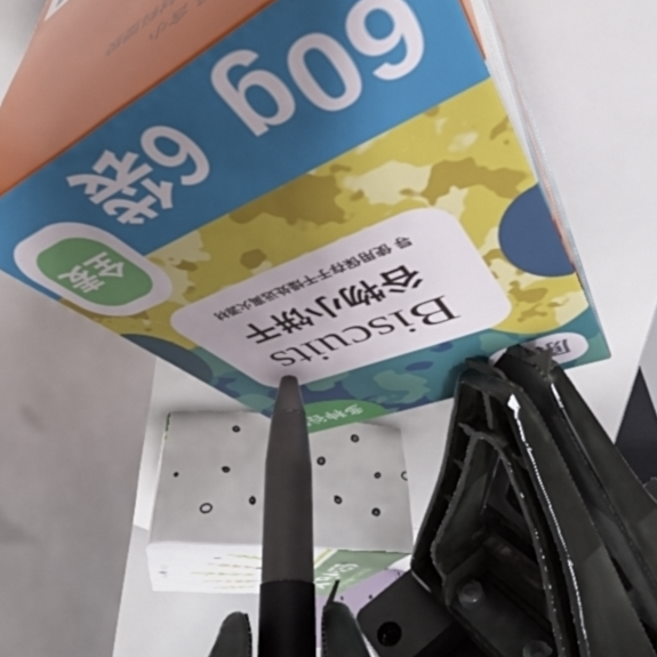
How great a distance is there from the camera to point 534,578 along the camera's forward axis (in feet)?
0.435

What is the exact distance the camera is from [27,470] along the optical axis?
0.143m

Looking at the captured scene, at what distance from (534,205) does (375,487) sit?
248 mm

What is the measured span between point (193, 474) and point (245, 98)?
9.86 inches

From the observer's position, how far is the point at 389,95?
6.2 cm

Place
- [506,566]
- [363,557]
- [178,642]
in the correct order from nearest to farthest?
[506,566] → [363,557] → [178,642]

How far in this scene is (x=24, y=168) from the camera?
7.2 centimetres

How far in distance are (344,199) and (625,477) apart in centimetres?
7.8

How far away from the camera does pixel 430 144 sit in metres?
0.068

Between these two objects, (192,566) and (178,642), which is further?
(178,642)

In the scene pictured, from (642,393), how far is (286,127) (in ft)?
2.300

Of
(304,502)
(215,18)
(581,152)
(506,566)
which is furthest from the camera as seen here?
(581,152)

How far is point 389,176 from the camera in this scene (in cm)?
7.2

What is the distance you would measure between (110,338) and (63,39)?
0.366 ft

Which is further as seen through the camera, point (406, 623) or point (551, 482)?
point (406, 623)

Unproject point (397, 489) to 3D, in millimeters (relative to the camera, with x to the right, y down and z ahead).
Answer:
(37, 87, 306)

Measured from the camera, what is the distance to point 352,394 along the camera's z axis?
12.5 centimetres

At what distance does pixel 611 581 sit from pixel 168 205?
0.103 metres

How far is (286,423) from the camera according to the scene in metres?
0.109

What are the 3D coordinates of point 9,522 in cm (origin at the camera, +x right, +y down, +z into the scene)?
(-7.8, 4.8, 13.5)

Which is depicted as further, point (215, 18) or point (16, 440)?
point (16, 440)

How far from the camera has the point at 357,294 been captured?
0.093 metres

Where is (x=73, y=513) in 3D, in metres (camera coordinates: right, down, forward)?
(-0.071, 0.052, 0.155)
